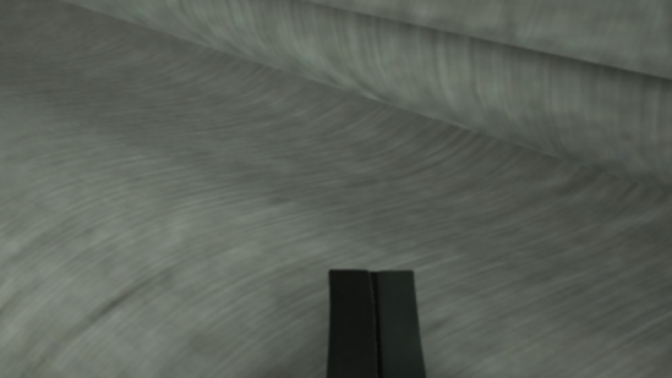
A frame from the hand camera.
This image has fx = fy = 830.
Query: Measure the gap from the fingertips to pixel (137, 148).
1) 22.9 cm
2) 13.4 cm
Result: 2
